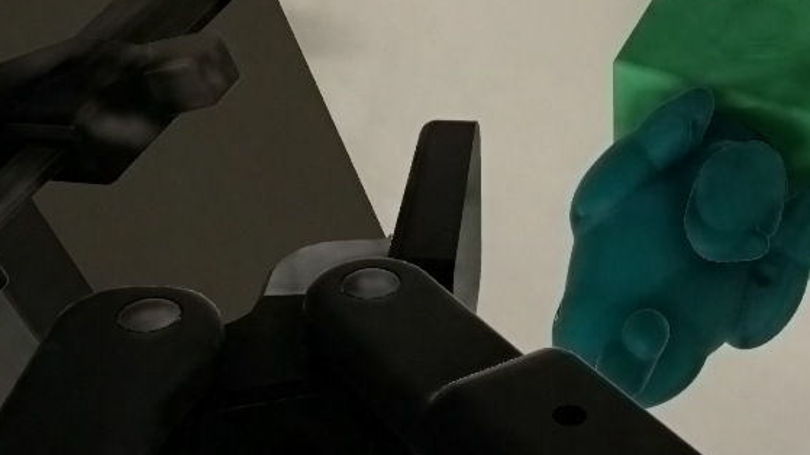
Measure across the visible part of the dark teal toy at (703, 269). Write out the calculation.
Actual size ≈ 5.4 cm
Edge pixels: (579, 181), (784, 327)
Size in the image = √((784 - 579)² + (327 - 181)²) = 252 px
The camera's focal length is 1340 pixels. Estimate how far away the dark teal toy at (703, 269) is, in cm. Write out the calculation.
Depth = focal length × actual size / size in the image = 1340 × 5.4 / 252 = 28.7 cm
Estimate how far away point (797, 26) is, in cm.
31.6
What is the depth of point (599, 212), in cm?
28.6
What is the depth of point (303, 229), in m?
1.957
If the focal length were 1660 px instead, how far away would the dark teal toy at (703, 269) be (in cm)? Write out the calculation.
Depth = focal length × actual size / size in the image = 1660 × 5.4 / 252 = 35.6 cm
